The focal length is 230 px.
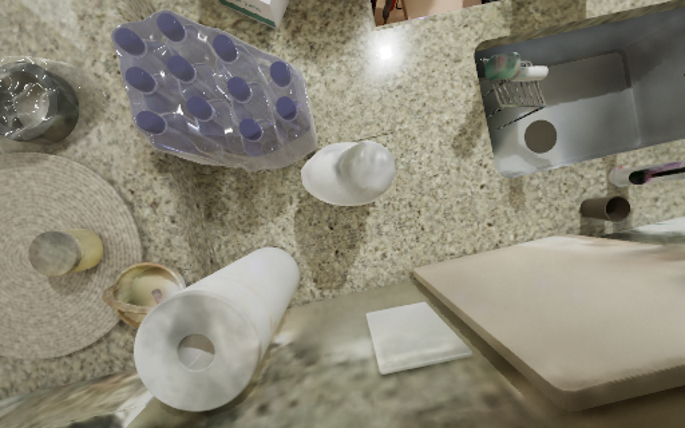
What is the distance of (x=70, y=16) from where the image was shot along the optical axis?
396mm

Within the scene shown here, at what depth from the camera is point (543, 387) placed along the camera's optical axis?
0.199 metres

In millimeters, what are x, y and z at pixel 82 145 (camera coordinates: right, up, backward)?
(-456, 121, -404)

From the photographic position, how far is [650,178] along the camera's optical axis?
0.463m

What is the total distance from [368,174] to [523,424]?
281 millimetres

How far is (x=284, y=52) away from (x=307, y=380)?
0.627m

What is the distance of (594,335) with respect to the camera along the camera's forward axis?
231 mm

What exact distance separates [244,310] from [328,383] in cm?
13.8

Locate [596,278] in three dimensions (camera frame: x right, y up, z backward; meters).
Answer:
(0.363, -0.093, -0.329)

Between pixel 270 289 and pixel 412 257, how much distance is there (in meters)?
0.340

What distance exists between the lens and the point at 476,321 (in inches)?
11.55

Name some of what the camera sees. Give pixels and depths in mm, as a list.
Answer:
- dark brown cylinder (602, 211): 501 mm
- white container (328, 174): 355 mm
- cutting board (581, 336): 233 mm
- paper towel roll (217, 341): 253 mm

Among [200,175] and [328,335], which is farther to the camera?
[200,175]

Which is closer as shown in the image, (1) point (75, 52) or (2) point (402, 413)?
(2) point (402, 413)

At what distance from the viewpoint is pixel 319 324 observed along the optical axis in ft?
1.423

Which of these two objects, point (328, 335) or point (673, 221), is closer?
point (328, 335)

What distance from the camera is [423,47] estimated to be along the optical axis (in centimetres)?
52.9

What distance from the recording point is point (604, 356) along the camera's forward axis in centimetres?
20.5
